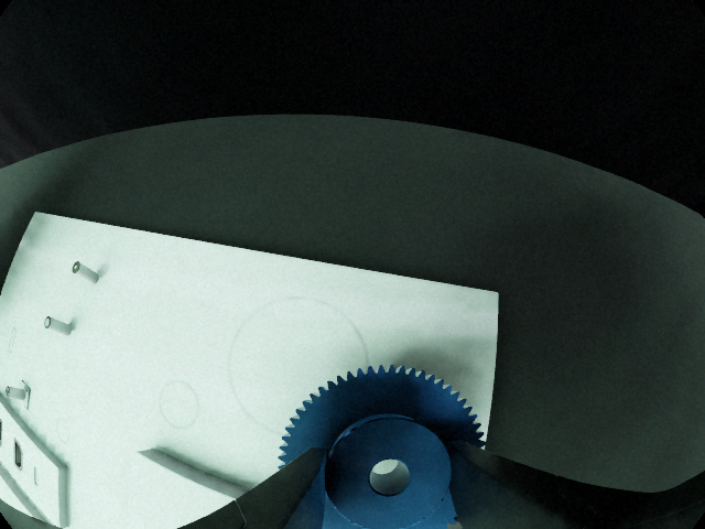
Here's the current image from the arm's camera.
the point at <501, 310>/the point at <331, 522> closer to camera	the point at <331, 522>
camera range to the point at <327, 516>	6.4 cm
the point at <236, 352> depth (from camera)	12.3 cm
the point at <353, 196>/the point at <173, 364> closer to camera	the point at <173, 364>
